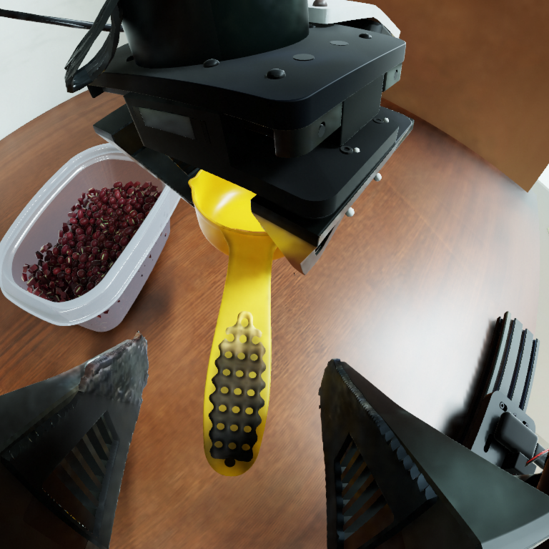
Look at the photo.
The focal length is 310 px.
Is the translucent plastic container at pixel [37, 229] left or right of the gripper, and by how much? 6.8 inches left
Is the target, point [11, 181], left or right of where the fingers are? left
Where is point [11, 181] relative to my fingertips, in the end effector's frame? 13.1 inches left, then 1.6 inches up, then 10.2 inches forward
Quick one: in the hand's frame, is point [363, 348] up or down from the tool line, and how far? 3.5 inches down
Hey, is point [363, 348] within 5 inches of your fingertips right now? nope
